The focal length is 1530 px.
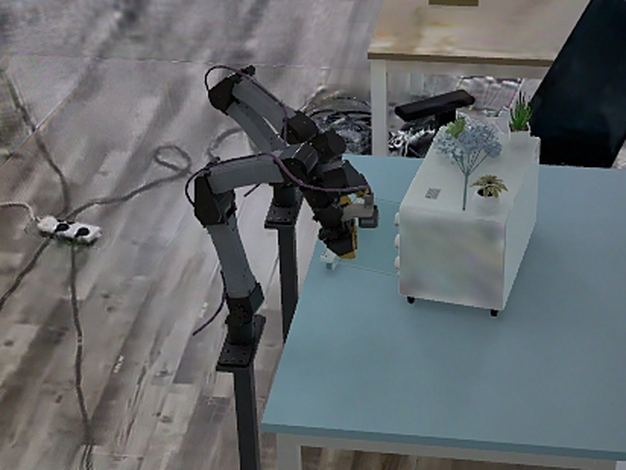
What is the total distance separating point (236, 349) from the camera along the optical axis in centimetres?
354.2

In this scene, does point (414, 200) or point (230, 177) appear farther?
point (414, 200)

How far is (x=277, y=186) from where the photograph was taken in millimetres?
4024

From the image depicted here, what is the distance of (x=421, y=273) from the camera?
3.640 metres

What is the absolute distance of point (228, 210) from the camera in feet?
11.224

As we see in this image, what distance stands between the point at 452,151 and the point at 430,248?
0.263 m

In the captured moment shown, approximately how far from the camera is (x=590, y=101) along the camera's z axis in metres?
4.690

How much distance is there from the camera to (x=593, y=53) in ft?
15.505

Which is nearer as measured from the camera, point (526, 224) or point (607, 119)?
point (526, 224)

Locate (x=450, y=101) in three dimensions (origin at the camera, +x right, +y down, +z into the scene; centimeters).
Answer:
(43.4, -42.2, 481.9)

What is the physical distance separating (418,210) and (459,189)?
13.2 centimetres

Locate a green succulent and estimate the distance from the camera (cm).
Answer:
(490, 193), 352.4 cm

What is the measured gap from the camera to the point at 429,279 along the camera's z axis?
364.3cm

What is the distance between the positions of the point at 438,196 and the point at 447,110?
1.257 metres

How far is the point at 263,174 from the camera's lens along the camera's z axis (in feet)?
10.738

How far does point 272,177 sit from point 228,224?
0.631ft

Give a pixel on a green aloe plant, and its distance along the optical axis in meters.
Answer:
(520,128), 3.779 meters

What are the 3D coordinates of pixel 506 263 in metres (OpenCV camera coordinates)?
(0.455, 0.068, 3.588)
